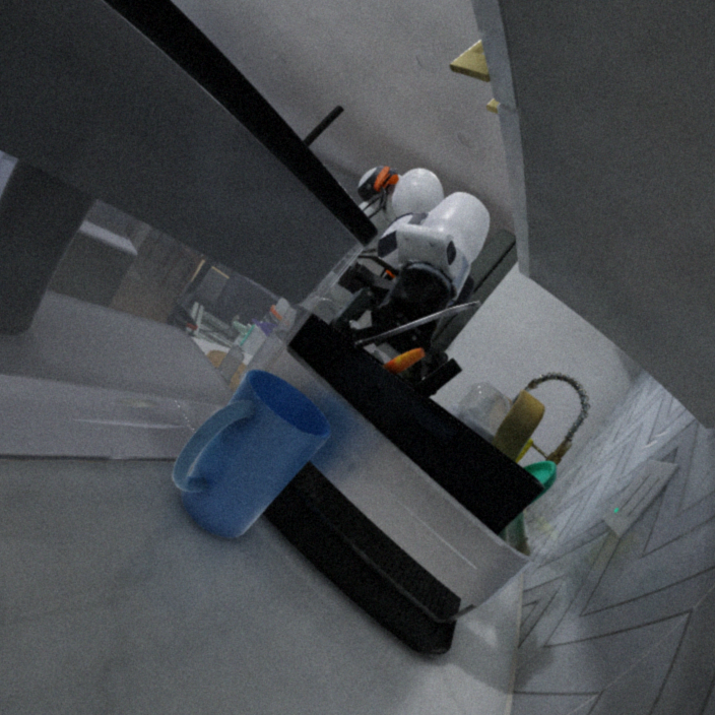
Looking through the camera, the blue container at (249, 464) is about 243 mm away.
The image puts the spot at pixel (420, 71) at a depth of 1605 mm.
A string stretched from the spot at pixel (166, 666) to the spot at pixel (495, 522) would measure 260 mm.
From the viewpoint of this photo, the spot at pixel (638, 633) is 182 mm away.
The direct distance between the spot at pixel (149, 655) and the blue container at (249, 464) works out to 139 mm.
